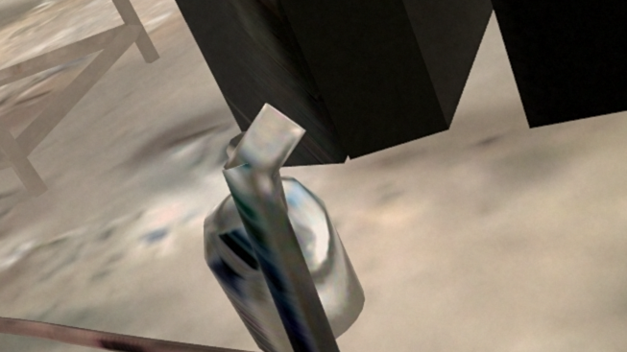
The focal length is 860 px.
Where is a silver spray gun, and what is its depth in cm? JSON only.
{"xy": [279, 243], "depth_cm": 57.0}
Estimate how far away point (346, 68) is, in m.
0.86
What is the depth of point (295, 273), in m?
0.58
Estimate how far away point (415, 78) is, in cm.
86.2
